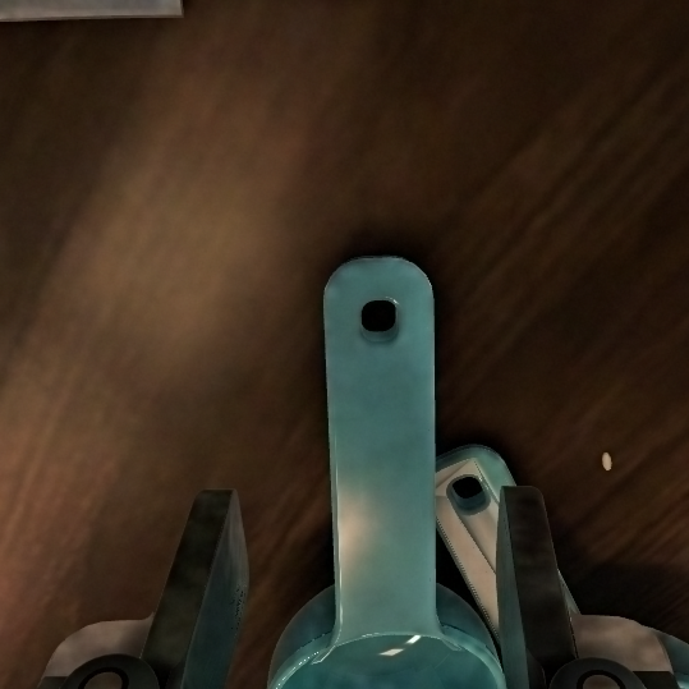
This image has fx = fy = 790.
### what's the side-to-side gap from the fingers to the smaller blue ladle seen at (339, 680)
left 0.014 meters

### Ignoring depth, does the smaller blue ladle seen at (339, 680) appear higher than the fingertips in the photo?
no

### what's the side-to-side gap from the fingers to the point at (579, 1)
right 0.034 meters

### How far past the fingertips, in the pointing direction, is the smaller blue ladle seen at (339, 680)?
approximately 0.046 meters

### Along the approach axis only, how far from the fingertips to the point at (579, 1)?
approximately 0.036 meters

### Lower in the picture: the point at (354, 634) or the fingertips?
the point at (354, 634)

